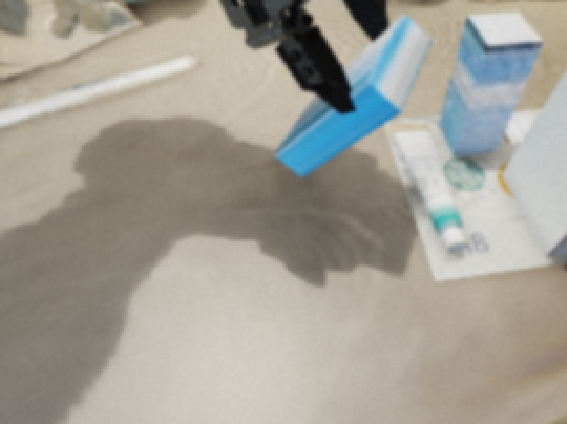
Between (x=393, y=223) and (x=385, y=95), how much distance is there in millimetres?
141

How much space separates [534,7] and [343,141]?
0.45 meters

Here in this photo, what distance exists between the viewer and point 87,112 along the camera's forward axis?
0.39m

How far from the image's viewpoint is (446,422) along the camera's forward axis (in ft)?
0.83

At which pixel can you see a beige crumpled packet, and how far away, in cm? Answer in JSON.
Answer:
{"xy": [9, 13], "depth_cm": 42.1}

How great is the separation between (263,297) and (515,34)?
0.24 m

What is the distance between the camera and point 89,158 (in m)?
0.36

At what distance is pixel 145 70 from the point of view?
413mm

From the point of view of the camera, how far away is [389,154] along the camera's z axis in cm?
35.5

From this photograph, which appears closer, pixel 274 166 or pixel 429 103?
pixel 274 166

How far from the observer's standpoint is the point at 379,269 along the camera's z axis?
11.87 inches

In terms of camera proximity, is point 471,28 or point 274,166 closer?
point 471,28

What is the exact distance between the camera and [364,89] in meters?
0.20

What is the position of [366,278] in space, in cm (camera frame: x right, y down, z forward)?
(6.0, 3.9, 29.9)

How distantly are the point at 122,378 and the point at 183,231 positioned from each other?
0.298 ft

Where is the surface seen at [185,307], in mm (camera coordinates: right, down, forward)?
(-55, 52, 296)

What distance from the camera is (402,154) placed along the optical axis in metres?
0.35

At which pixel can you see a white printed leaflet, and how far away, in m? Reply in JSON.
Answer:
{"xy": [477, 183], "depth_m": 0.333}
